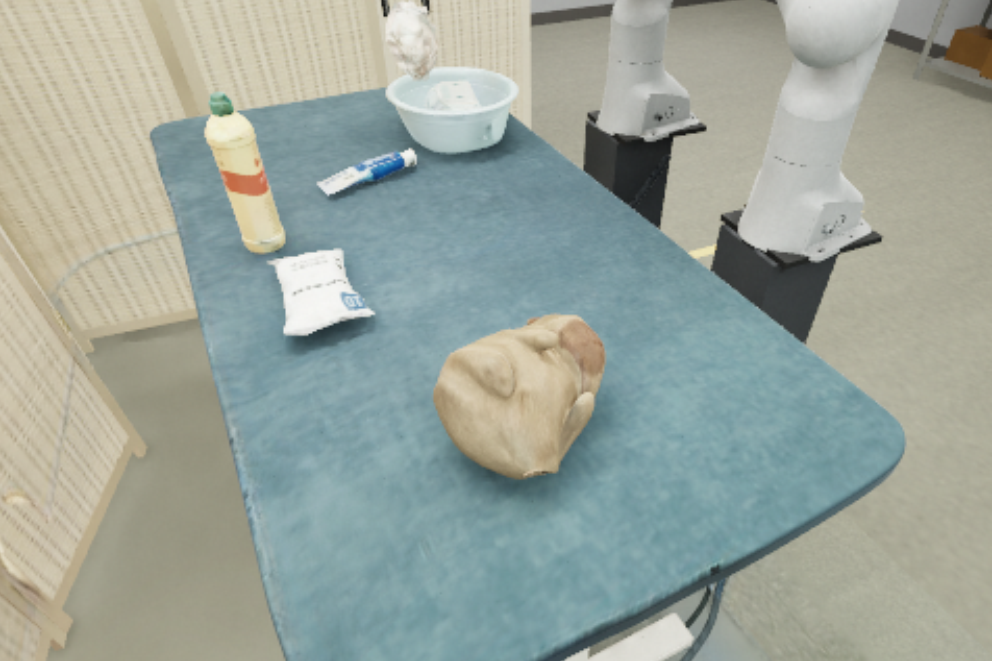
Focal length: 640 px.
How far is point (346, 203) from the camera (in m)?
1.135
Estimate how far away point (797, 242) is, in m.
1.013
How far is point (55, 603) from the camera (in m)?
1.313
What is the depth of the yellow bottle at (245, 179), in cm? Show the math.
Physical size ≈ 20.5 cm
Opposite edges: (223, 116), (272, 252)
Size in the image = sqrt((272 - 223)^2 + (252 - 116)^2) = 145 px
Distance from the camera = focal length * physical size / size in the image = 640 * 20.5 / 145 = 90.5 cm
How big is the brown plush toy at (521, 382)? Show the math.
Physical size ≈ 19.3 cm
Opposite edges: (473, 460), (564, 314)
Size in the image = sqrt((564 - 473)^2 + (460 - 314)^2) = 172 px
